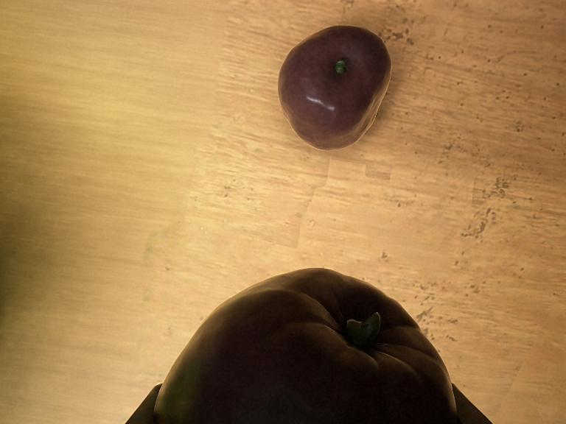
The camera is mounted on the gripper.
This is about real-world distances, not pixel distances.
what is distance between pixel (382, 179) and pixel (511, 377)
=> 14.4cm.
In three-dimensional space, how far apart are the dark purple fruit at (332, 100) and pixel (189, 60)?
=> 11.1cm.
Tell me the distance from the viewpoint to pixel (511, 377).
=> 24.3cm.
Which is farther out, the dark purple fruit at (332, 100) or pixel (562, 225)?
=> Pixel (562, 225).
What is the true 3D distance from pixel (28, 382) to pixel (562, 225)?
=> 34.3cm.
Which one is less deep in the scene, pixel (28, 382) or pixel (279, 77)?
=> Pixel (279, 77).
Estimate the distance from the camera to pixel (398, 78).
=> 25.1cm.
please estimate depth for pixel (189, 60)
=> 25.3cm.
